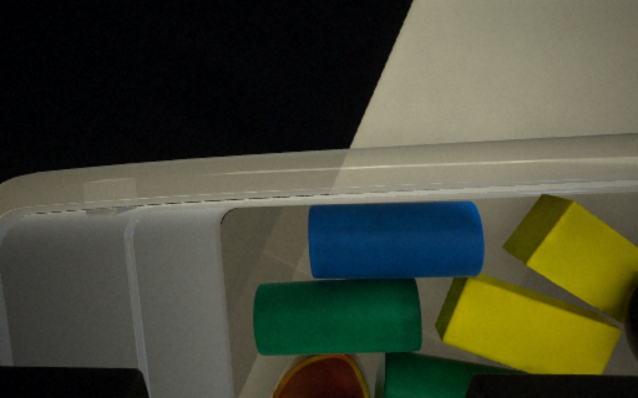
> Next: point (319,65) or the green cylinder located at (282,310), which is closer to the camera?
green cylinder located at (282,310)
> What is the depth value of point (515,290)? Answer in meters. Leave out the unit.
0.178
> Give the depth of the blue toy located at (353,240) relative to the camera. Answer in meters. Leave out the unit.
0.164
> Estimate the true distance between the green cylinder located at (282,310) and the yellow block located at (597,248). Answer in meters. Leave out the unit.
0.117
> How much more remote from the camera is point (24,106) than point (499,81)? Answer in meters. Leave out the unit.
0.791
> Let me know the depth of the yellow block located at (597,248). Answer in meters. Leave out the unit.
0.167
